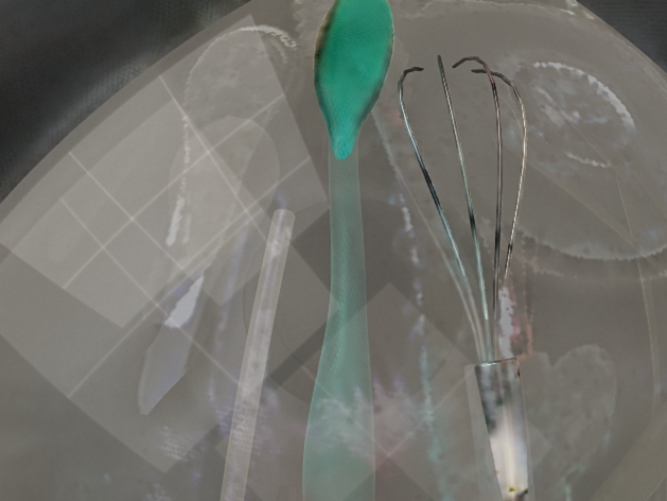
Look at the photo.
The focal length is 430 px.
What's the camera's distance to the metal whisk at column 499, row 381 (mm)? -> 110 millimeters
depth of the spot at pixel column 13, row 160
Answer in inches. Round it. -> 5 inches
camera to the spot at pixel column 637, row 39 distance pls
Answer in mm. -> 159 millimeters
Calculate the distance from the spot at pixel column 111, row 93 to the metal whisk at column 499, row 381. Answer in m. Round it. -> 0.18 meters
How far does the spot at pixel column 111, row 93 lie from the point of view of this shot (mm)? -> 156 millimeters
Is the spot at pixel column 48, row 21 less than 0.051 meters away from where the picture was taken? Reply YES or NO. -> NO
